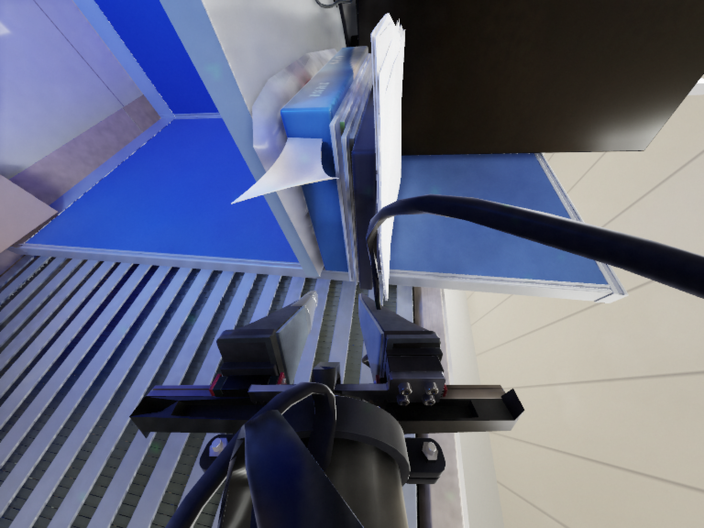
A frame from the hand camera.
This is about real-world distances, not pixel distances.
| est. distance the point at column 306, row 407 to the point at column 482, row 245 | 38.7 cm |
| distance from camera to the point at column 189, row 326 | 38.0 cm |
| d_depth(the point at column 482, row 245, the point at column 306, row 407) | 29.5 cm |
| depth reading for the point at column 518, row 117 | 44.1 cm |
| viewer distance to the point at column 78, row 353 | 35.3 cm |
